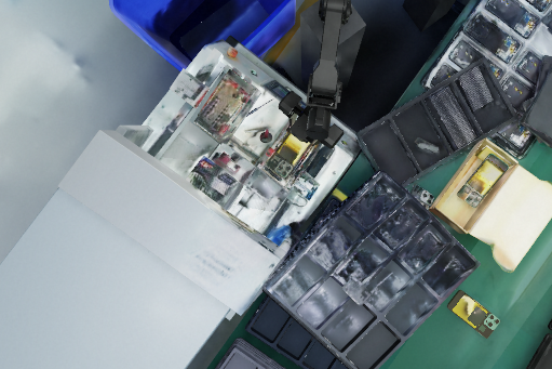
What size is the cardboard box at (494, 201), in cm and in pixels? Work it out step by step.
Actual size ≈ 30.5 cm
Opposite edges: (454, 173), (539, 234)
Size in the image = √((539 - 454)² + (234 - 173)²) = 105 px
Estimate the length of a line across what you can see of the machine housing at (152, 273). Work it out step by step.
Actual size ≈ 54.4 cm
Opposite edges: (50, 197), (219, 324)
Size in the image = √((219 - 50)² + (324 - 197)²) = 211 px
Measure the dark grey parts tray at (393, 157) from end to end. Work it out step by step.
Actual size ≈ 44.7 cm
Opposite edges: (371, 165), (501, 87)
Size in the image = √((501 - 371)² + (165 - 87)²) = 152 px
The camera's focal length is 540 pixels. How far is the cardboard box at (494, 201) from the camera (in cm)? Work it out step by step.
Distance = focal length × actual size / size in the image = 540 × 30.5 / 105 = 156.9 cm
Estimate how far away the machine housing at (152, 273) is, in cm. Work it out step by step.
Distance = focal length × actual size / size in the image = 540 × 54.4 / 211 = 139.2 cm
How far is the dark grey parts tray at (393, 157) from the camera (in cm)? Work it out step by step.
Distance = focal length × actual size / size in the image = 540 × 44.7 / 152 = 158.8 cm
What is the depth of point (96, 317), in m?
1.41
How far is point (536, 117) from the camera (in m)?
1.54
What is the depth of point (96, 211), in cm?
138.8
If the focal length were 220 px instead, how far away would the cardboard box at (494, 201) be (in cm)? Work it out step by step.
Distance = focal length × actual size / size in the image = 220 × 30.5 / 105 = 63.9 cm
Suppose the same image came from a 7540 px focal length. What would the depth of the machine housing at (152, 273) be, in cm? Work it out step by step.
Distance = focal length × actual size / size in the image = 7540 × 54.4 / 211 = 1944.0 cm
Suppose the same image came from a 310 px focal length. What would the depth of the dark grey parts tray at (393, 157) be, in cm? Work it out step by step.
Distance = focal length × actual size / size in the image = 310 × 44.7 / 152 = 91.2 cm
